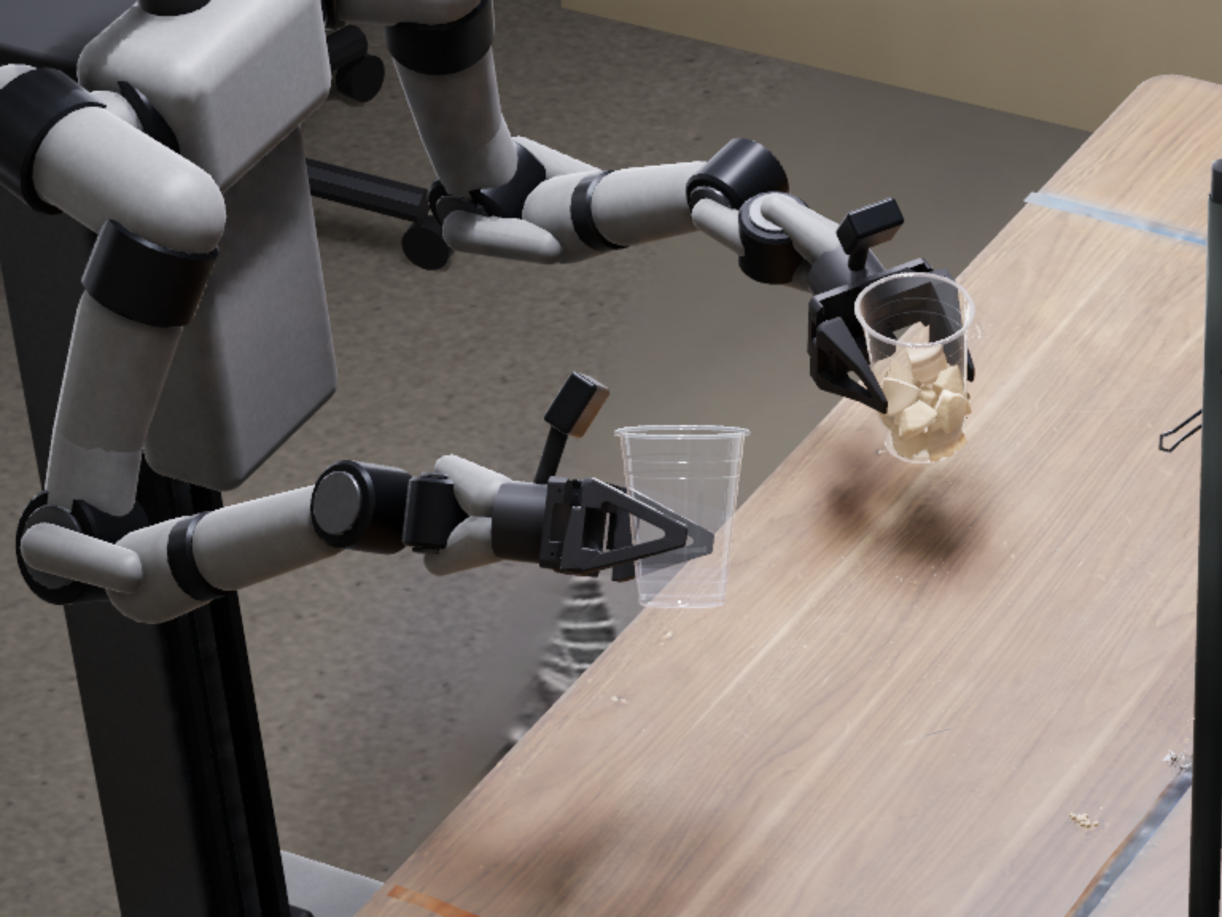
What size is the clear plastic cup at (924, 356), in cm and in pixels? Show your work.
True span ≈ 13.9 cm
Edge pixels: (906, 272), (946, 450)
Apparent span = √((946 - 906)² + (450 - 272)²) = 182 px
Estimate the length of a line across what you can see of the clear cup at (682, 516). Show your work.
True span ≈ 12.8 cm
Edge pixels: (682, 425), (682, 607)
Apparent span = 607 - 425 = 182 px
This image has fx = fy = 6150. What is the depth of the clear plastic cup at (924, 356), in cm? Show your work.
Depth = focal length × true span / apparent span = 6150 × 13.9 / 182 = 469.7 cm
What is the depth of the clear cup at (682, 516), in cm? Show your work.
Depth = focal length × true span / apparent span = 6150 × 12.8 / 182 = 432.5 cm
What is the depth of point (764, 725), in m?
4.57
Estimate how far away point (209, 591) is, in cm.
453.1
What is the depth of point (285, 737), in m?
6.03
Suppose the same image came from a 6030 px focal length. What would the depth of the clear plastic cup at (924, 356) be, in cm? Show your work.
Depth = focal length × true span / apparent span = 6030 × 13.9 / 182 = 460.5 cm
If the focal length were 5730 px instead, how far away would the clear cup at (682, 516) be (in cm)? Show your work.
Depth = focal length × true span / apparent span = 5730 × 12.8 / 182 = 403.0 cm
